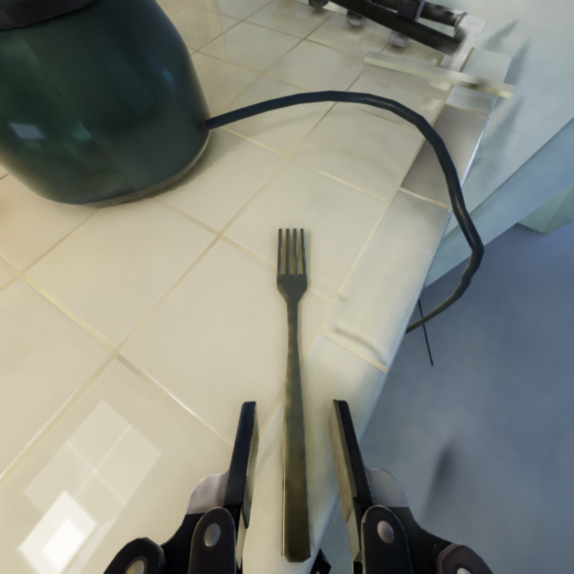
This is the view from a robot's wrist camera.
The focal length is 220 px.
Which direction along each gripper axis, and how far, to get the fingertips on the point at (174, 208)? left: 10.2 centimeters, up: 7.3 centimeters, forward: 13.3 centimeters
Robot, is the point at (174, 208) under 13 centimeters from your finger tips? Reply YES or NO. NO
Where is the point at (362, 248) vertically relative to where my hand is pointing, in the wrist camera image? up: 4.8 centimeters
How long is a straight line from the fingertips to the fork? 2.1 centimeters
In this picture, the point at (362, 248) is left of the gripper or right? right
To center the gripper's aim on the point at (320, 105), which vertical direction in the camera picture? up
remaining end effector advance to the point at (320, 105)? 25.0 centimeters
